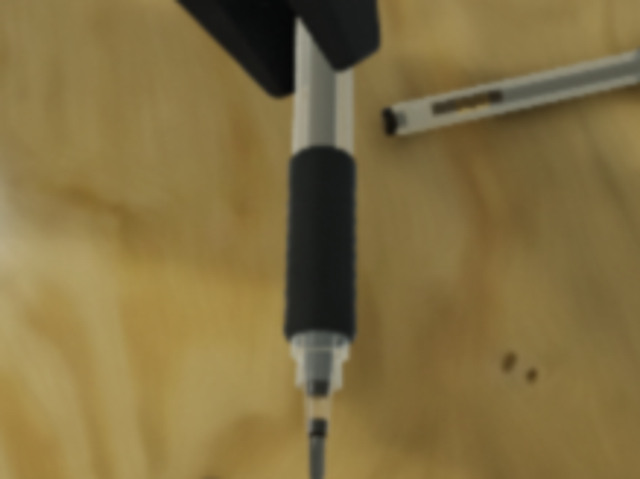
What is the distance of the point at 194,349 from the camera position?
224 mm

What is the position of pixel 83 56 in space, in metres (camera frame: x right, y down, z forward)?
(-0.080, -0.060, 0.267)

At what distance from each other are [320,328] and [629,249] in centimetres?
15.8

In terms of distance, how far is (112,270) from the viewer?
0.771ft

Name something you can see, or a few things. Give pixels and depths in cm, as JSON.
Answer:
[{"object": "clear pen", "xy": [428, 109], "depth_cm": 24.4}, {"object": "ink refill", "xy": [322, 389], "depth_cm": 10.8}]

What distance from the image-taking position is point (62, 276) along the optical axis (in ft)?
0.770

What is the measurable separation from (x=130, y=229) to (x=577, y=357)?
0.140m

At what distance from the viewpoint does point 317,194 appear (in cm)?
11.6

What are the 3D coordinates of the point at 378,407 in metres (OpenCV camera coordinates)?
(0.017, 0.049, 0.216)

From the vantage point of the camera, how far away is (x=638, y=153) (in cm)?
24.7

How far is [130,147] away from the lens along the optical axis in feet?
0.827

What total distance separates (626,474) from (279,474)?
0.315 feet

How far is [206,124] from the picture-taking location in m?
0.255

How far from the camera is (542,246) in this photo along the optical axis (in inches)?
9.25
